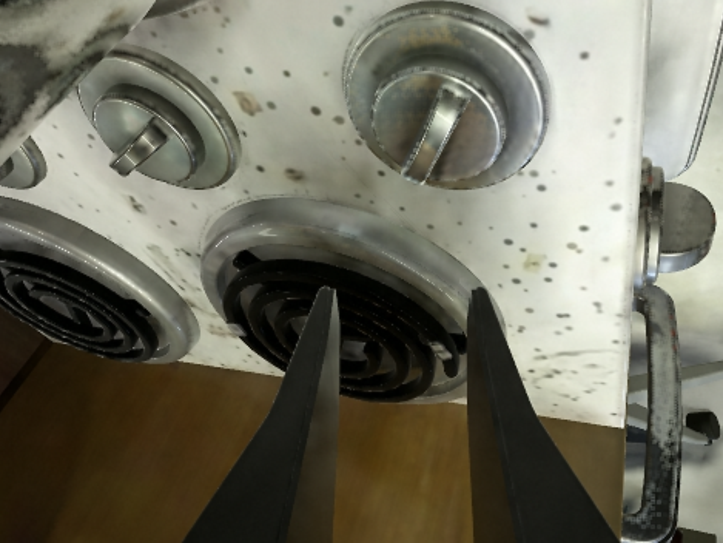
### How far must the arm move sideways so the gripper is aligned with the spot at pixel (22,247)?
187mm left

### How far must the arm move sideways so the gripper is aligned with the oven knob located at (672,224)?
105mm right

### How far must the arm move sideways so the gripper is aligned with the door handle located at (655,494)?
125mm right

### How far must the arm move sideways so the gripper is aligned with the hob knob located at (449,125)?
10mm right

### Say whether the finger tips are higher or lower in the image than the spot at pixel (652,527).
higher

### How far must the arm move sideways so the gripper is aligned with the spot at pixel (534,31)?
29mm right

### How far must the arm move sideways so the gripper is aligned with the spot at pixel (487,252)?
28mm right

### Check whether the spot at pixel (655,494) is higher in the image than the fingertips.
no

